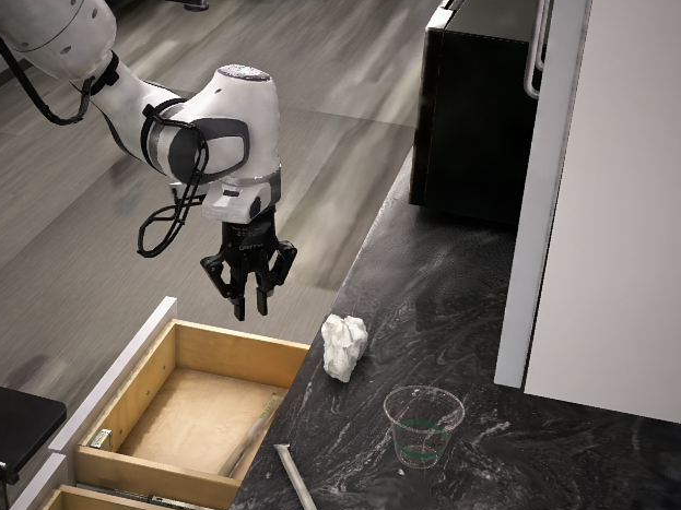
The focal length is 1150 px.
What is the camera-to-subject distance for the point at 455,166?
194.4cm

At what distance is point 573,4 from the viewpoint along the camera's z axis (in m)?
0.652

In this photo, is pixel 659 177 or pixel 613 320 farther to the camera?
pixel 613 320

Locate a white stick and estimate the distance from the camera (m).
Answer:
[290,467], 1.376 m

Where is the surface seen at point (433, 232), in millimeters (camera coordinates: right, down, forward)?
(160, -39, 1977)

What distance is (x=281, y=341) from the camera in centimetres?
177.2

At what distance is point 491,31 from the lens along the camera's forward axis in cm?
185.6

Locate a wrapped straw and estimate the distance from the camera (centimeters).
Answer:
(271, 405), 174.0 centimeters

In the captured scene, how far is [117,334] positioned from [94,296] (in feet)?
0.728

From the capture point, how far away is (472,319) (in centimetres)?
173.0

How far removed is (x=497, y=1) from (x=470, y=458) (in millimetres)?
914

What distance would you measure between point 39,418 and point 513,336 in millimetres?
1039

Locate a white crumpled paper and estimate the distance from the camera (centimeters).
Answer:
(339, 333), 158.7 centimeters

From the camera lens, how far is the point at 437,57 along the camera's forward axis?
1866 mm

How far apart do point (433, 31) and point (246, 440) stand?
0.716 metres

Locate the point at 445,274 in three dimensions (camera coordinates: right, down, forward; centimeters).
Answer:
(16.9, 3.2, 184.7)

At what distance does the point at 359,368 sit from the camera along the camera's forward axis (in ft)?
5.229

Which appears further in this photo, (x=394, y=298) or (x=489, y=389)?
(x=394, y=298)

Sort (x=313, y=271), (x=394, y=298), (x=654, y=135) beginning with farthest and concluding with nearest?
(x=313, y=271), (x=394, y=298), (x=654, y=135)

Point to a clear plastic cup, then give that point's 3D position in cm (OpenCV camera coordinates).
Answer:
(430,422), at (11.2, 21.0, 144.2)

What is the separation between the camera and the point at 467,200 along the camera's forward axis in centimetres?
196.6
